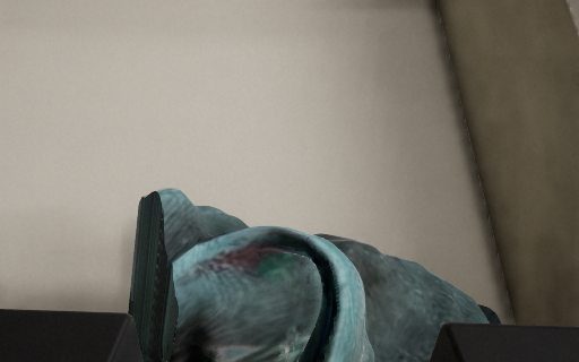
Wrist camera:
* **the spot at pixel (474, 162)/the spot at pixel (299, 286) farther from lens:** The spot at pixel (474, 162)
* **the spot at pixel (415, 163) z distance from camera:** 0.344m
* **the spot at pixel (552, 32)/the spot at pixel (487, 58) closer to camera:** The spot at pixel (552, 32)
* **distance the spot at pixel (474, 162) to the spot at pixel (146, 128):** 0.190m
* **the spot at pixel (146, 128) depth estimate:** 0.316m
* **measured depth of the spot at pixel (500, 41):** 0.327m
